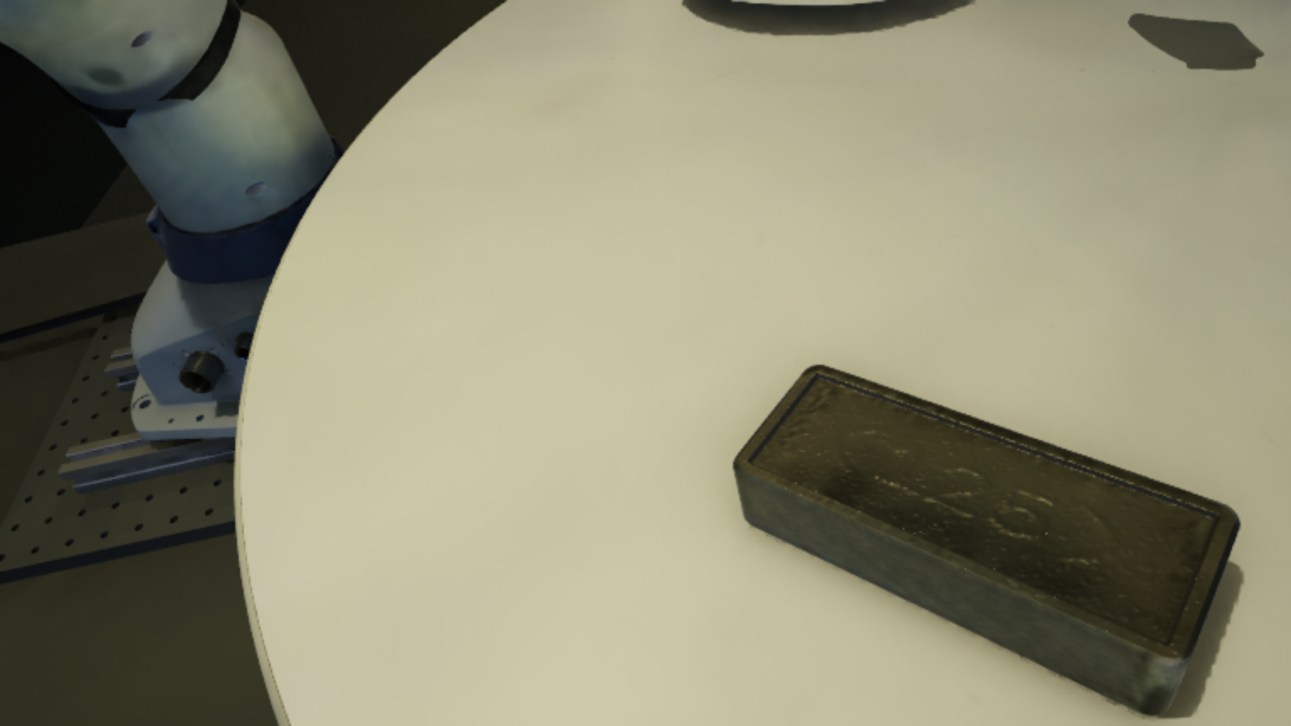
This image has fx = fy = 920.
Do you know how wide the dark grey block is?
5.7 centimeters
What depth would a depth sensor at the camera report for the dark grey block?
24.9 centimeters
